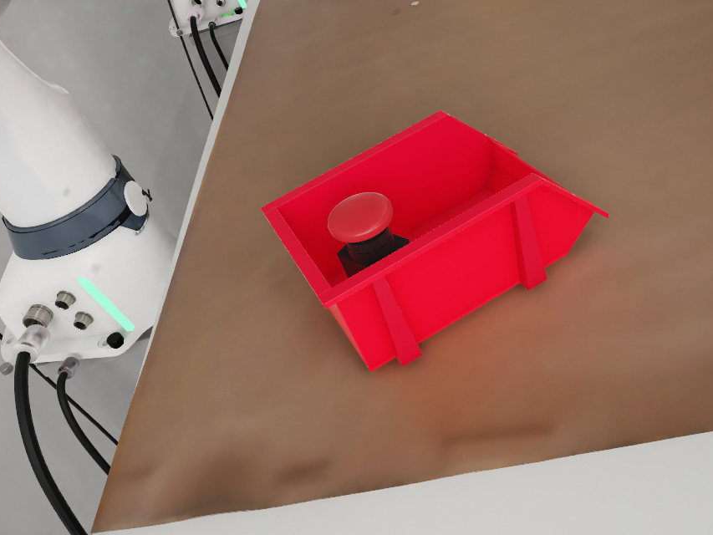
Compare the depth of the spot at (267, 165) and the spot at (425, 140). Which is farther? spot at (267, 165)
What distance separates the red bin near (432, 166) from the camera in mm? 453
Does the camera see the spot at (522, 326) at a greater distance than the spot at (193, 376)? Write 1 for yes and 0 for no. 0
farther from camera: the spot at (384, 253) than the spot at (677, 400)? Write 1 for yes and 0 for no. 1
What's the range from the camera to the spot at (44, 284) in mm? 636
